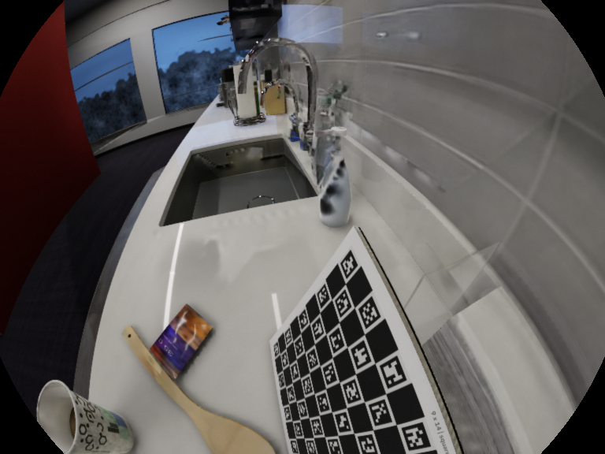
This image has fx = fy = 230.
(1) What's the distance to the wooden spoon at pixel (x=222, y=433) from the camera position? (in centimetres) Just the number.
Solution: 17.1
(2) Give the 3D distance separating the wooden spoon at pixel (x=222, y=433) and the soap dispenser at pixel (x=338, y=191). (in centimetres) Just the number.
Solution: 40.4
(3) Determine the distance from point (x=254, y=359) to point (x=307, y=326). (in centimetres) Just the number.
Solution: 12.2
